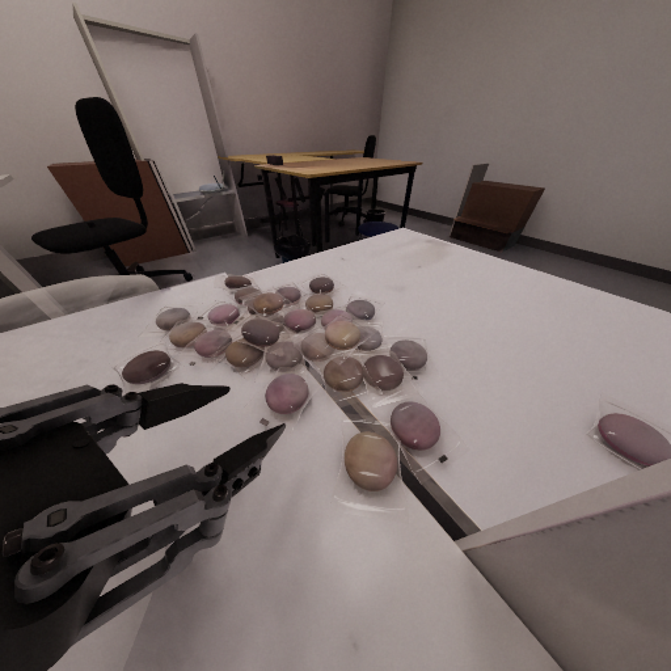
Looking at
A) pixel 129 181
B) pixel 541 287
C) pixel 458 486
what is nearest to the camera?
pixel 458 486

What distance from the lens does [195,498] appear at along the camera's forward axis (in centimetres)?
8.5

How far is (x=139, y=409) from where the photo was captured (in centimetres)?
13.6

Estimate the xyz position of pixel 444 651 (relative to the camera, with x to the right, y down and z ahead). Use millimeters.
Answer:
(62, 180, 128)

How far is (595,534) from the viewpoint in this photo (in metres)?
0.079

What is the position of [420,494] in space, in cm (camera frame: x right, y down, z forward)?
(28.8, 54.2, 76.6)

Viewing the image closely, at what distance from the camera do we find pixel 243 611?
0.456ft

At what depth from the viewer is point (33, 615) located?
5.5 cm

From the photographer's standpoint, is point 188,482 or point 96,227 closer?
point 188,482

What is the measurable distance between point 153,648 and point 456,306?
0.453m

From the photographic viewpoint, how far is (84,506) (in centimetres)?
7.3

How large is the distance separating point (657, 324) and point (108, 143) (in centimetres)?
200.7

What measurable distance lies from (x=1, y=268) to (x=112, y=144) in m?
0.734

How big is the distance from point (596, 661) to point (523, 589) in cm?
2.8

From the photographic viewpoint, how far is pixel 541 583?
0.110 metres

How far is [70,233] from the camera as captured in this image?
1.116 metres

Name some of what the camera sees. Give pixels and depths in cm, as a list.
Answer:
- brown wrapped disc (224,285): 39.4 cm
- office chair (110,140): 109.2 cm

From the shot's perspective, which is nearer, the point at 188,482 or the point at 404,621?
the point at 188,482
